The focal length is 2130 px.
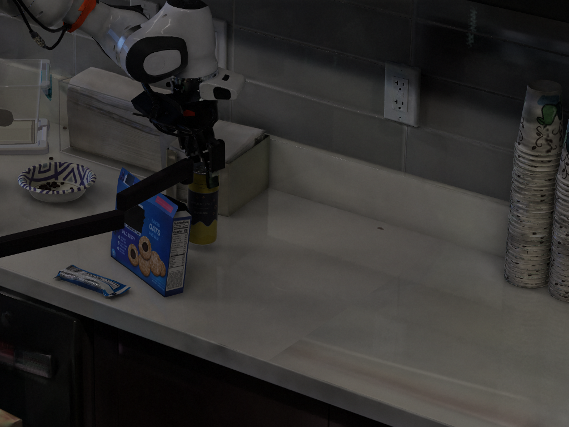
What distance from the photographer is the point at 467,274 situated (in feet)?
12.654

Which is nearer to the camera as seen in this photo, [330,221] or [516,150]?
[516,150]

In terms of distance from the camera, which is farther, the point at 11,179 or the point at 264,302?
the point at 11,179

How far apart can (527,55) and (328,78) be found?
439 mm

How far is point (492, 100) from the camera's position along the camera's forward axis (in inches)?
151.31

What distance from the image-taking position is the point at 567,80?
374.0 cm

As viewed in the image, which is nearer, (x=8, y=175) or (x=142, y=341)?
(x=142, y=341)

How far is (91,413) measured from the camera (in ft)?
12.751

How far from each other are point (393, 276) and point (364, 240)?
0.158 m

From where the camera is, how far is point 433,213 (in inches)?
156.76

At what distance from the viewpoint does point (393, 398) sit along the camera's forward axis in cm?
343.8

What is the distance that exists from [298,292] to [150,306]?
0.266 metres

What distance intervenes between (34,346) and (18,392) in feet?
0.399

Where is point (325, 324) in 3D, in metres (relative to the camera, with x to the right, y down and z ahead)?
(0.071, 0.192, 3.666)

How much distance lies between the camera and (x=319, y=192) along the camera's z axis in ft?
13.525

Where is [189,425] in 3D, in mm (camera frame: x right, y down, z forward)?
(-167, 372, 3734)

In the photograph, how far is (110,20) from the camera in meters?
3.732
